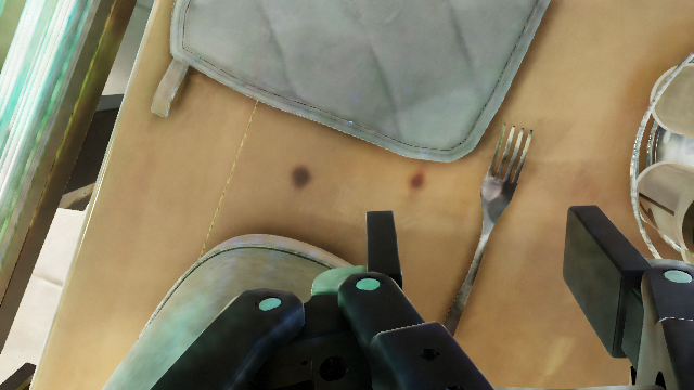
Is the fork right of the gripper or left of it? right
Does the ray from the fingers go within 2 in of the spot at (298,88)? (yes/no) no
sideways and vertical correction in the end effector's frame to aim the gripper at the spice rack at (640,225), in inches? right 5.1, then down 3.0
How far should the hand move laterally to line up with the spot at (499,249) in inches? right 2.4
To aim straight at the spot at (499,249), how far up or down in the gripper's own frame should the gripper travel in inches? down 4.5
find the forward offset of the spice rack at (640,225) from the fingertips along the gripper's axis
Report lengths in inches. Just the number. 7.4
